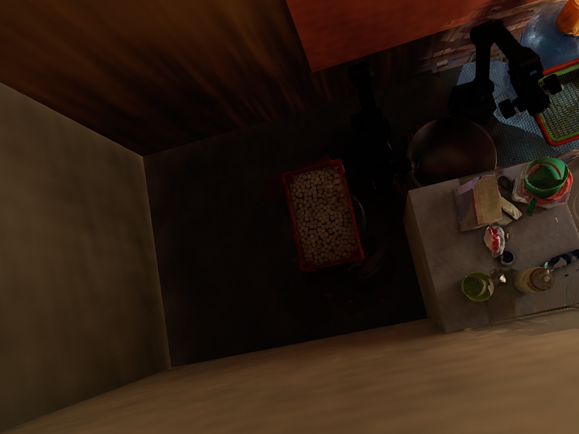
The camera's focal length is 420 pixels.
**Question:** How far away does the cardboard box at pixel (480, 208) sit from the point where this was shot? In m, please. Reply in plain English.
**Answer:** From the lens, the cardboard box at pixel (480, 208) is about 1.15 m away.

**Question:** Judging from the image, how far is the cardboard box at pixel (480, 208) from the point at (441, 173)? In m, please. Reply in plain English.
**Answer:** distance from the cardboard box at pixel (480, 208) to the point at (441, 173) is roughly 0.78 m

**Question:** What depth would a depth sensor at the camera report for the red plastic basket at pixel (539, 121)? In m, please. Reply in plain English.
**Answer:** The photo places the red plastic basket at pixel (539, 121) at a depth of 1.37 m.

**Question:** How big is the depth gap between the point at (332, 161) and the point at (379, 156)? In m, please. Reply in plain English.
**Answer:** In this image, the point at (332, 161) is behind the point at (379, 156) by roughly 0.37 m.

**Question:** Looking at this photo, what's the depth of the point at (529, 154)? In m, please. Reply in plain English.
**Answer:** Along the camera's viewing axis, the point at (529, 154) is 1.83 m out.

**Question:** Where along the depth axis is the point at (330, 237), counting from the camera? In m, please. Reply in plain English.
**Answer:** From the viewpoint of this photo, the point at (330, 237) is 1.68 m away.

